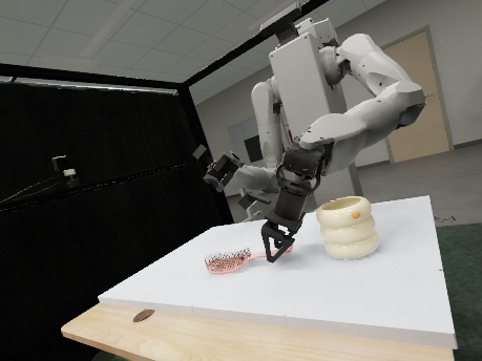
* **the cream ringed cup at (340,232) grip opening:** 0.101 meters
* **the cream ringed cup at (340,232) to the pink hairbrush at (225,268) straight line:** 0.273 meters
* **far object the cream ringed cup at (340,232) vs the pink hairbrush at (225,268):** the pink hairbrush
